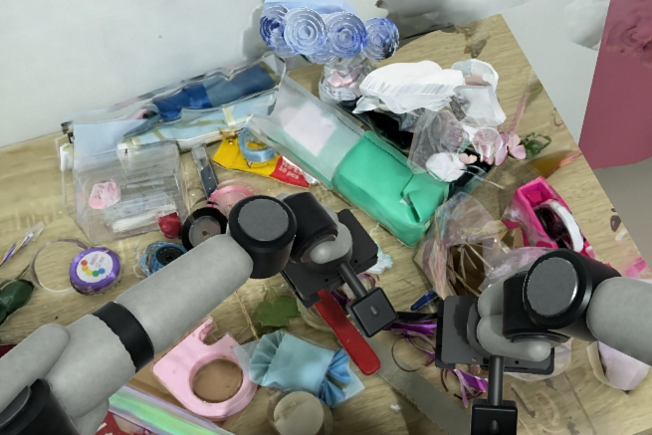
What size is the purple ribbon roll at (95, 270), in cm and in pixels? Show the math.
True span ≈ 7.4 cm
Edges: (69, 279), (123, 261)
Apparent span = √((123 − 69)² + (279 − 261)²) = 57 px
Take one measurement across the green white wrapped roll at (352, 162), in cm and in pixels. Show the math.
True span ≈ 27.1 cm
Edges: (273, 108), (431, 217)
Apparent span = √((431 − 273)² + (217 − 108)²) = 192 px
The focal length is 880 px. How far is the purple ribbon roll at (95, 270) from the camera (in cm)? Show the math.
Depth = focal length × true span / apparent span = 880 × 7.4 / 57 = 114.2 cm
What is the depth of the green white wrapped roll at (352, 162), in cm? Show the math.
Depth = focal length × true span / apparent span = 880 × 27.1 / 192 = 124.2 cm
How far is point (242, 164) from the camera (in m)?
1.30
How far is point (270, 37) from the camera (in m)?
1.13
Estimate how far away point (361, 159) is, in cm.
118.8
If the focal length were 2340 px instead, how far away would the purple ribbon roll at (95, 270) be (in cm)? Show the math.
Depth = focal length × true span / apparent span = 2340 × 7.4 / 57 = 303.8 cm
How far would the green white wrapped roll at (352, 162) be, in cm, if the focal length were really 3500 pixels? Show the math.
Depth = focal length × true span / apparent span = 3500 × 27.1 / 192 = 494.0 cm
